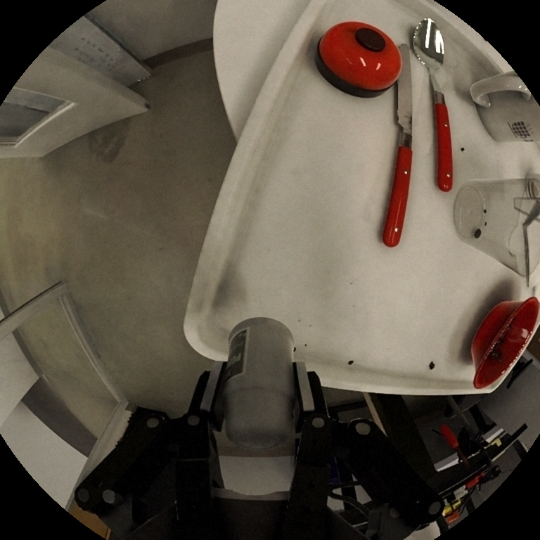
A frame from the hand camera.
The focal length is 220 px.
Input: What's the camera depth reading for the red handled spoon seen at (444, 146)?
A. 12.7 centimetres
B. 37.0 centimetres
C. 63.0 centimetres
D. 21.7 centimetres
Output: A.
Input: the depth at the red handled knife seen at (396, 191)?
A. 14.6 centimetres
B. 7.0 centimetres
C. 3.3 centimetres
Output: A.
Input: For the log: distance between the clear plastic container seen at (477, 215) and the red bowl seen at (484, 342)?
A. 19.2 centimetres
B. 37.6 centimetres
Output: A.
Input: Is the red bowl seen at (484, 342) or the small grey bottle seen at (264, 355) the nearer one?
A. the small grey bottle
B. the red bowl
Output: A.
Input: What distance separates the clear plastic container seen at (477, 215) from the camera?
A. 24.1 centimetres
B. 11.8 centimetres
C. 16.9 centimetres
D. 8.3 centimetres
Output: B.
